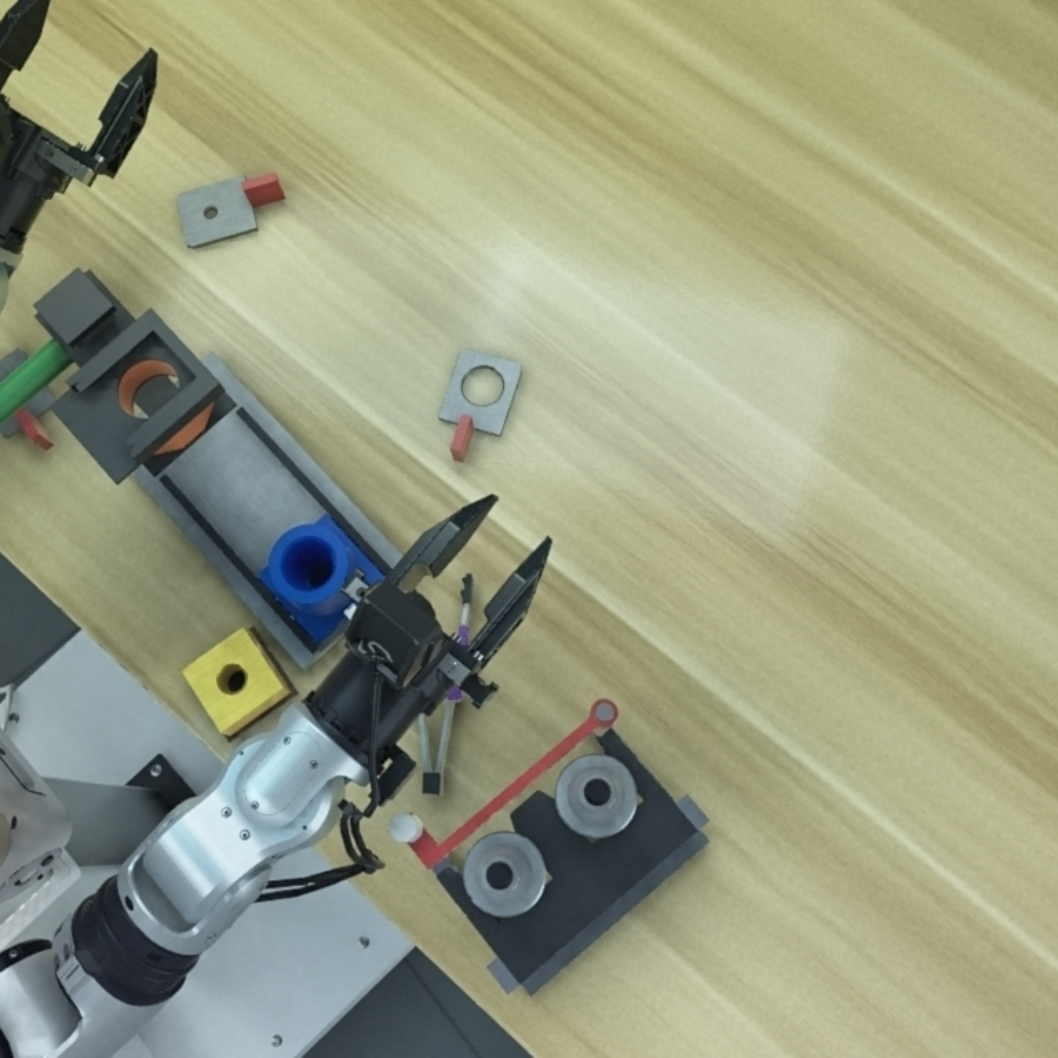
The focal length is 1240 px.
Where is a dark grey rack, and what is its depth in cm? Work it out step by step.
Location: (569, 908)
Opposite edges: (460, 908), (641, 760)
Span in the image = √((641 − 460)² + (908 − 760)²) = 234 px
Actual span ≈ 12.5 cm
Distance from the camera = focal length × actual span ÷ span in the image = 1240 × 12.5 ÷ 234 = 66.2 cm
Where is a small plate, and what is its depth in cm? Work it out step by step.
Location: (230, 200)
Opposite edges: (180, 223), (283, 193)
Span in the image = √((283 − 180)² + (223 − 193)²) = 107 px
Actual span ≈ 7.7 cm
Distance from the camera = focal length × actual span ÷ span in the image = 1240 × 7.7 ÷ 107 = 89.2 cm
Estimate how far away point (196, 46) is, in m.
0.925
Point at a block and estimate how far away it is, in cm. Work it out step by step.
Location: (229, 697)
Opposite edges: (203, 707), (275, 657)
Span in the image = √((275 − 203)² + (707 − 657)²) = 88 px
Actual span ≈ 5.6 cm
Distance from the camera = focal length × actual span ÷ span in the image = 1240 × 5.6 ÷ 88 = 78.9 cm
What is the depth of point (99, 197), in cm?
90.2
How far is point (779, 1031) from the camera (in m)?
0.720
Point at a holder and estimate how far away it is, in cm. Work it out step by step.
Location: (509, 863)
Opposite edges: (504, 831), (504, 917)
Span in the image = 917 − 831 = 86 px
Actual span ≈ 4.4 cm
Distance from the camera = focal length × actual span ÷ span in the image = 1240 × 4.4 ÷ 86 = 63.4 cm
